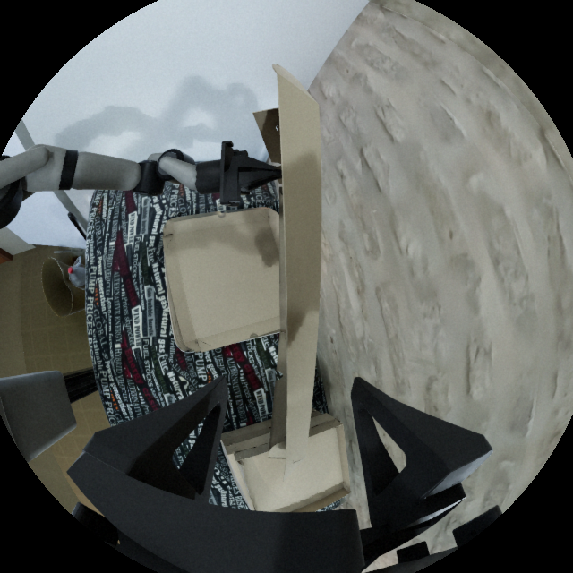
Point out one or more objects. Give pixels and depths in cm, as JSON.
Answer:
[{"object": "tan cardboard tray", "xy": [203, 277], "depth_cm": 62.4}]

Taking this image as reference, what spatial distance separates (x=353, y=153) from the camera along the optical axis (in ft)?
1.43

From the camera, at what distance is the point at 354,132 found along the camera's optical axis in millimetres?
411

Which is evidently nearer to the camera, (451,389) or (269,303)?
(451,389)

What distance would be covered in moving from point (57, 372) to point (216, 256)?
60.9 centimetres

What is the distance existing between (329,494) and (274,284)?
789 mm

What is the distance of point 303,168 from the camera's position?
100mm

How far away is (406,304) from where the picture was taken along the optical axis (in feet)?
1.27

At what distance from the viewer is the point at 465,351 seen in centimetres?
26.9

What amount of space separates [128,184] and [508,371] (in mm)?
681

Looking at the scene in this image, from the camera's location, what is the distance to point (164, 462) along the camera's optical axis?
0.04m

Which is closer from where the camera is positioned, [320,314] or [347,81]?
[347,81]

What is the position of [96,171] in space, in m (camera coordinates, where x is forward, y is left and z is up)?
(0.199, 0.282, 0.171)

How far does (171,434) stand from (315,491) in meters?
0.79

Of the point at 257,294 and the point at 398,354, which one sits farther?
the point at 257,294

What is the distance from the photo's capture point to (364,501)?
51.5 centimetres

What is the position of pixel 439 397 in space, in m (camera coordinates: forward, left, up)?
(0.314, -0.303, -0.219)

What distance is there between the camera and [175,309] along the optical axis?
559mm
